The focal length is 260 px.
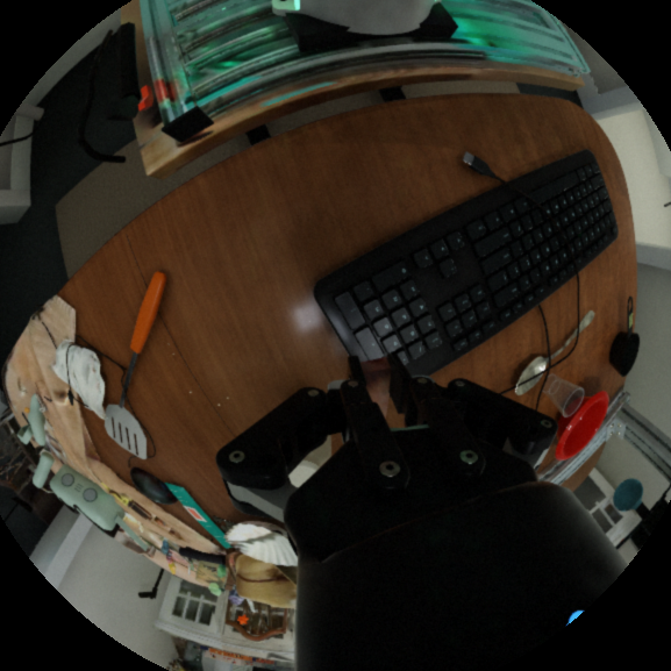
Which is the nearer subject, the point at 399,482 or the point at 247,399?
the point at 399,482

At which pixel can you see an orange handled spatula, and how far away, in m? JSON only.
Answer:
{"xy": [161, 279], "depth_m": 0.222}

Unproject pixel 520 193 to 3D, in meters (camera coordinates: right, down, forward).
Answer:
(0.196, -0.146, 0.200)

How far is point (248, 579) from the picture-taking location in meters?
0.383

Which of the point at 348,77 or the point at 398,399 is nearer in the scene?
the point at 398,399

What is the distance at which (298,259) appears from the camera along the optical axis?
23.5 cm

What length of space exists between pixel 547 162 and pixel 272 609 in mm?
2195

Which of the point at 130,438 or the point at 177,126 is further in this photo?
the point at 130,438

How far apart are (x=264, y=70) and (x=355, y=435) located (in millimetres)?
297

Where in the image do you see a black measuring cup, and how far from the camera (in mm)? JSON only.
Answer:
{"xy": [625, 358], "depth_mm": 292}

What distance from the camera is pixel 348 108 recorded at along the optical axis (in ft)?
2.447

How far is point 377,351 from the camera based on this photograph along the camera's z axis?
0.814 feet

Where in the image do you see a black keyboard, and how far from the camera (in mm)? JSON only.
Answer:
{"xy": [447, 299], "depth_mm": 239}

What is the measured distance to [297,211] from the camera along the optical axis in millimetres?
219

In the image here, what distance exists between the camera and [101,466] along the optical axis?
1.068 ft

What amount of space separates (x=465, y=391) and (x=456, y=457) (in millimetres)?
51

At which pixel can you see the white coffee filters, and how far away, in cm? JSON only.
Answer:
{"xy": [245, 540], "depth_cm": 39.0}

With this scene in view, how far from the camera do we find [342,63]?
0.169 m

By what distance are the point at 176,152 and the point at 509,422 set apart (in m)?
0.361

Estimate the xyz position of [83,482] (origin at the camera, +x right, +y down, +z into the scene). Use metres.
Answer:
(-0.576, 0.347, 0.335)

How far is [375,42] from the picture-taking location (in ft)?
0.456
